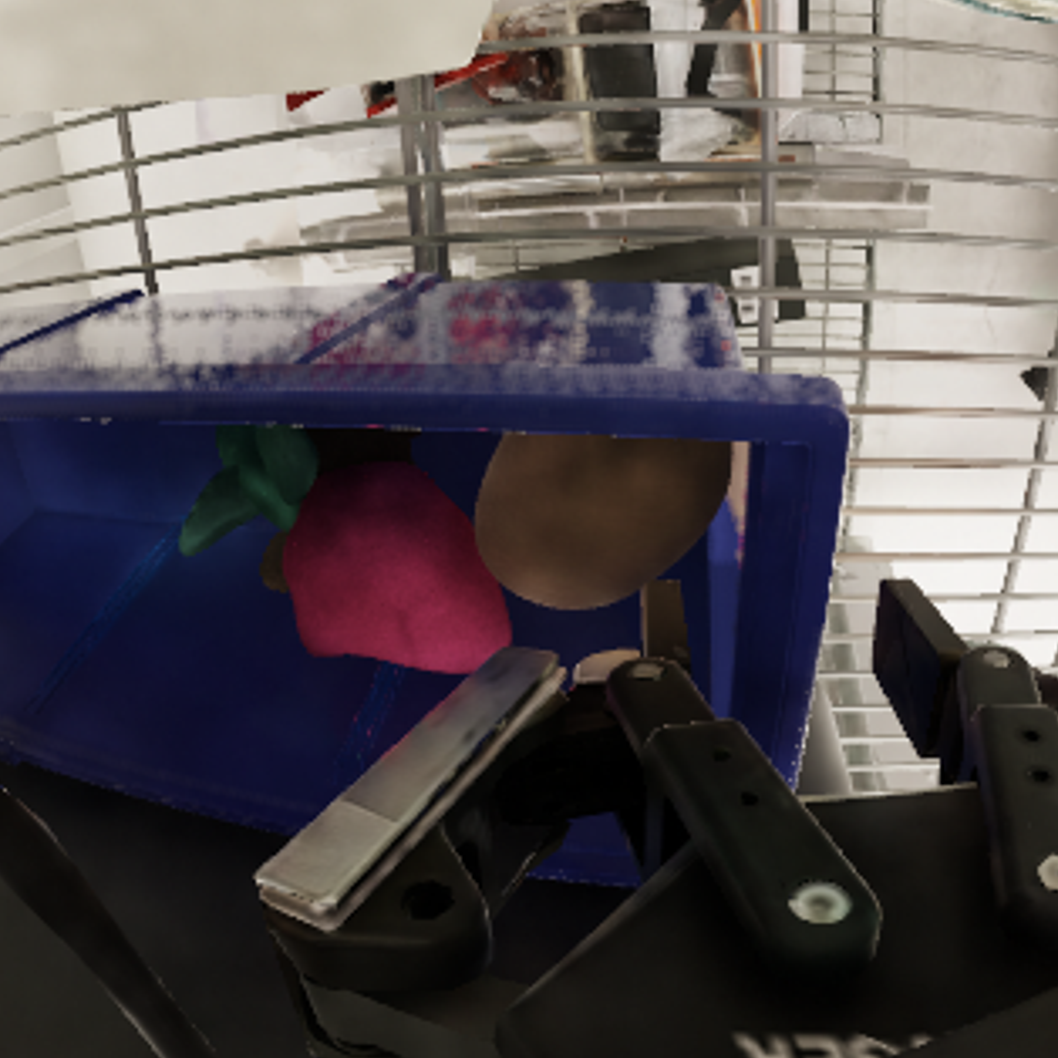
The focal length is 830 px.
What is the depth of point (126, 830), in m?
0.209
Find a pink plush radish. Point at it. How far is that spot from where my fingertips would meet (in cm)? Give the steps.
Where the fingertips would meet: pixel (776, 622), depth ≈ 16.9 cm
Pink plush radish: pixel (436, 608), depth ≈ 23.0 cm
Forward = object depth - fingertip depth = 23.0 - 16.9 = 6.1 cm
Right of the fingertips ≈ -8.5 cm
Down from the fingertips ≈ 0.7 cm
Straight-line distance = √(forward² + right² + down²) = √(6.1² + (-8.5)² + 0.7²) = 10.5 cm
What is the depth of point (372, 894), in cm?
7.5
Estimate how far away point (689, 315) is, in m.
0.205
